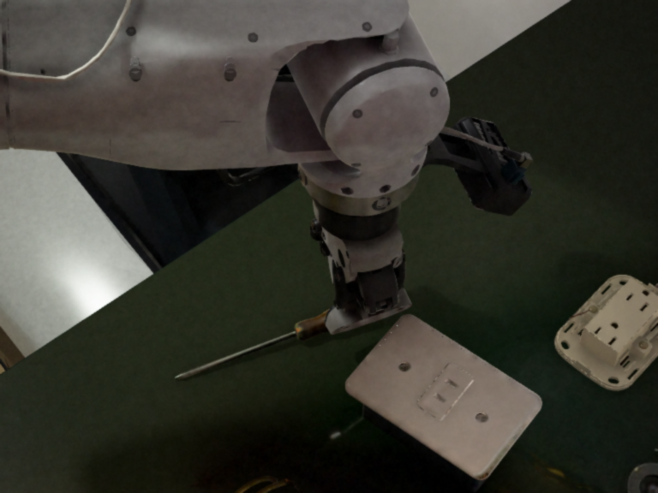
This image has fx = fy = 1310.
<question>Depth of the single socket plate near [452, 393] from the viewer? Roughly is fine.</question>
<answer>0.87 meters</answer>
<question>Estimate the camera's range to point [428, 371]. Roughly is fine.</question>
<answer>0.88 meters</answer>
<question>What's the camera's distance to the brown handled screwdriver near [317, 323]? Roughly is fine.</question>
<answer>0.95 meters</answer>
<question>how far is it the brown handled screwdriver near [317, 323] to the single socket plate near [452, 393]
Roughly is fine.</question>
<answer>0.13 meters</answer>
